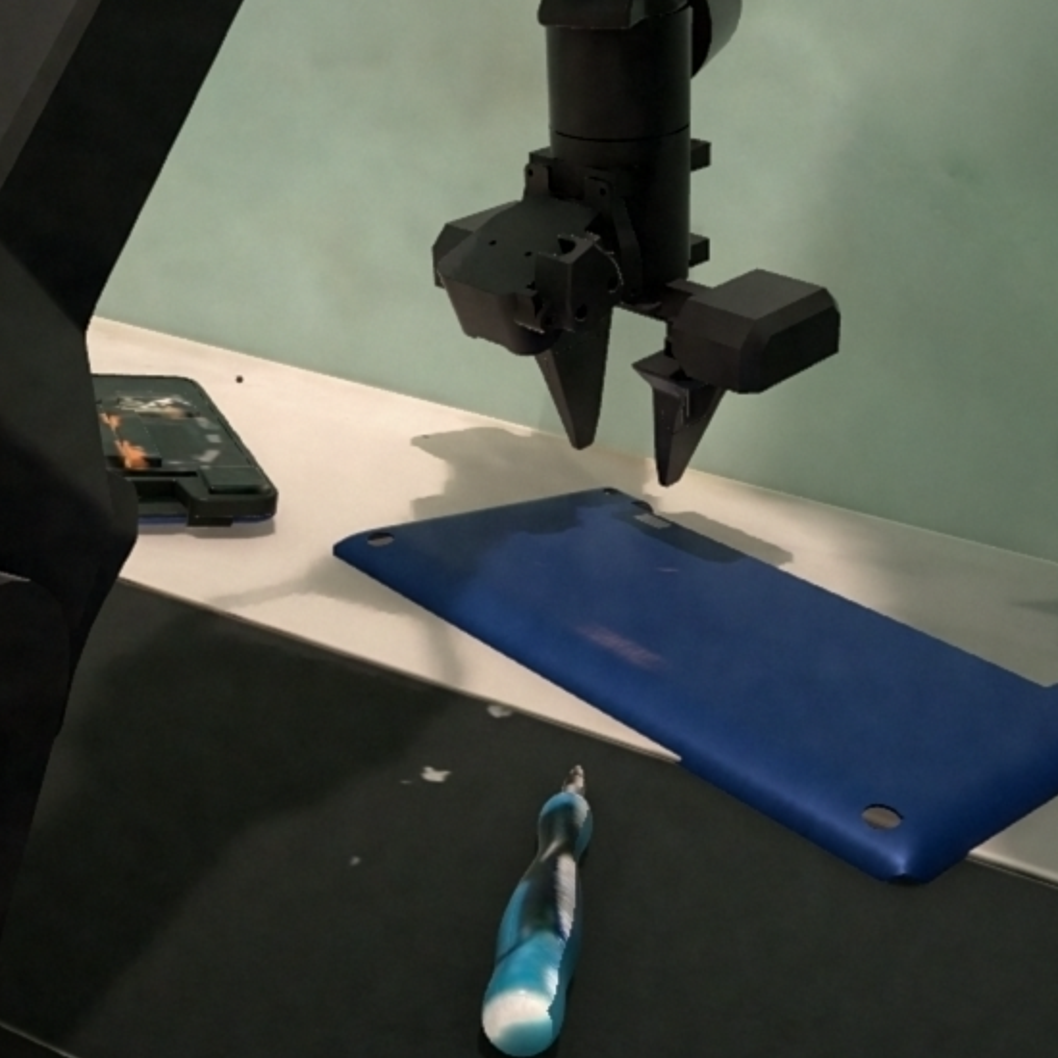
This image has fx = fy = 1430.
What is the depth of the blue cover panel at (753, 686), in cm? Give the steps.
Real size ≈ 25.4 cm
Edge pixels: (386, 526), (1034, 809)
Size in the image = sqrt((1034 - 386)^2 + (809 - 526)^2) = 707 px
Depth = focal length * real size / size in the image = 1430 * 25.4 / 707 = 51.4 cm
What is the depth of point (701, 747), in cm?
43.2
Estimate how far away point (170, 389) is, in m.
0.666
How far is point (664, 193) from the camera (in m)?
0.565
